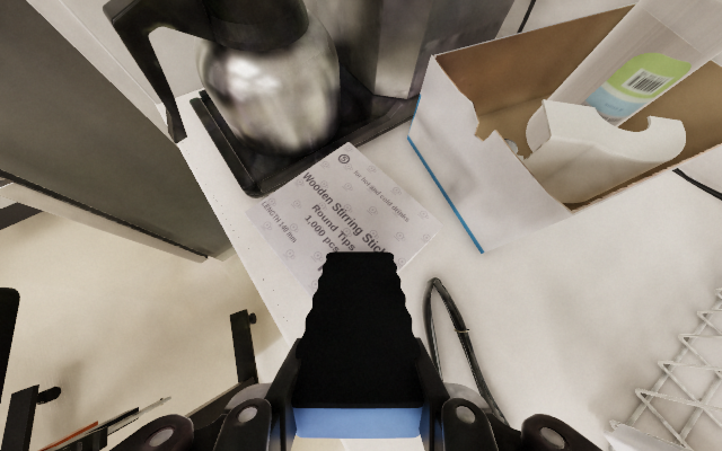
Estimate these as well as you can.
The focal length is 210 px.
Prompt: Estimate the distance from the camera to the foam block at 353,342. Answer in a sentence.
Response: I'd say 9.2 cm.

Prompt: checking depth order, the white dish rack at 628,439 or point 439,403 nearer the camera? Answer in a sentence.
Response: Point 439,403 is the nearer one.

Prompt: How much further from the lens than the white printed packet at 346,210 is point 484,70? Answer in a sentence.
Response: The gap is 6.0 cm.

Prompt: Which sits further from the lens, the steel coffee carafe at 266,81 or point 219,360? Answer in a sentence.
Response: It's point 219,360.

Prompt: please estimate depth for point 386,241
Tell me briefly.
Response: Approximately 20.6 cm.

Prompt: Compute the depth of point 352,167 in camera coordinates. Tell me briefly.
Response: About 23.9 cm from the camera.

